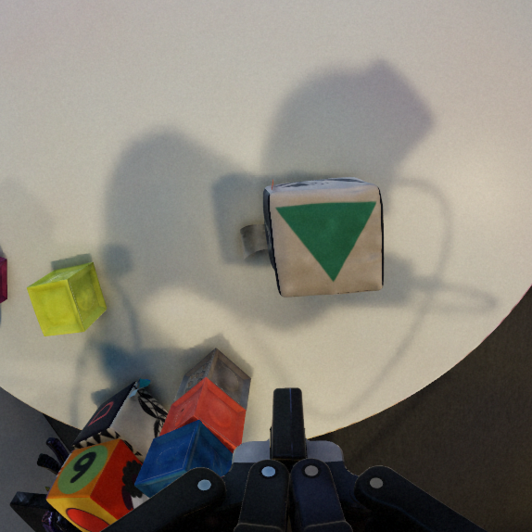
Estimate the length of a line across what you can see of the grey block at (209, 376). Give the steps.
Actual span ≈ 7.3 cm
Edge pixels: (185, 373), (251, 382)
Apparent span = √((251 − 185)² + (382 − 373)²) = 67 px
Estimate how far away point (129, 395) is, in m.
0.361
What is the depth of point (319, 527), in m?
0.075
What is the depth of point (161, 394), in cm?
39.5
